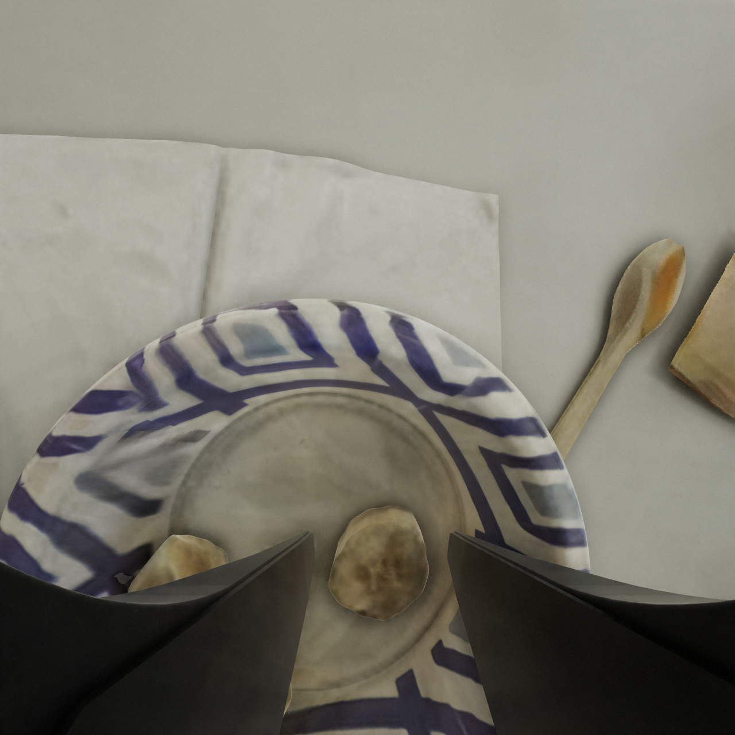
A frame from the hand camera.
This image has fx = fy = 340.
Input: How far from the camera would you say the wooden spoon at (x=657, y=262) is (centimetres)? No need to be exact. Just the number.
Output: 14
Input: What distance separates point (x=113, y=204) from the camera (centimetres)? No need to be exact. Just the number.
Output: 12
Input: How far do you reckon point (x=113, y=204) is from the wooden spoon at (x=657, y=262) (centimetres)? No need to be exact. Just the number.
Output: 21
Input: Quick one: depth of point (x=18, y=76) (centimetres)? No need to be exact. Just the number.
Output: 12
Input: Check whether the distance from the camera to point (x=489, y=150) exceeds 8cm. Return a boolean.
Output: true
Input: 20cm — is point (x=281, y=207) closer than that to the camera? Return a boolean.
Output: true
